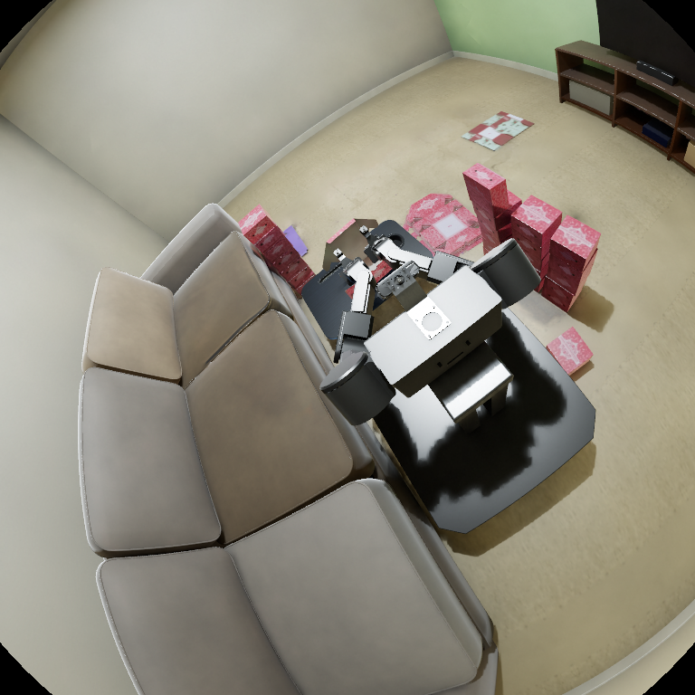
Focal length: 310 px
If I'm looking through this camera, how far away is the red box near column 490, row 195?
866 mm

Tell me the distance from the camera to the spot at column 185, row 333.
1350 mm

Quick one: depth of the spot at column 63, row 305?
1159 mm

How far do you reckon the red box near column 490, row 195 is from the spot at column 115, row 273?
1705 mm

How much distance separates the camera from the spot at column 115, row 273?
1270 mm

